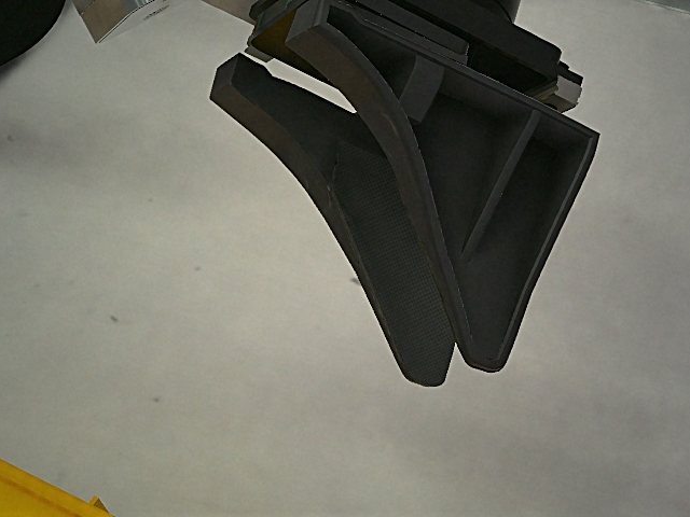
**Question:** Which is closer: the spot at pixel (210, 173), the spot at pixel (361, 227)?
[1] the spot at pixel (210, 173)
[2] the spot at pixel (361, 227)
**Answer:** 2

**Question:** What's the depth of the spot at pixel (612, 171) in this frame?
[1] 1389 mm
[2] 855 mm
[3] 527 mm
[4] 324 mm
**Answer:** 2

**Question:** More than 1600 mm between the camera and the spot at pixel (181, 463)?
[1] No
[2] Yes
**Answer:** 1

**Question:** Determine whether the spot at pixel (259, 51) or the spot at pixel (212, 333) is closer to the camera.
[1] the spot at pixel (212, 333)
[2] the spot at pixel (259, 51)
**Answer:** 2

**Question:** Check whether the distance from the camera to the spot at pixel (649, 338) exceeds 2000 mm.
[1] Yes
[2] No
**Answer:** 2

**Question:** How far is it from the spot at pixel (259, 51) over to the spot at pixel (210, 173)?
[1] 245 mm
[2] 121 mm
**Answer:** 1

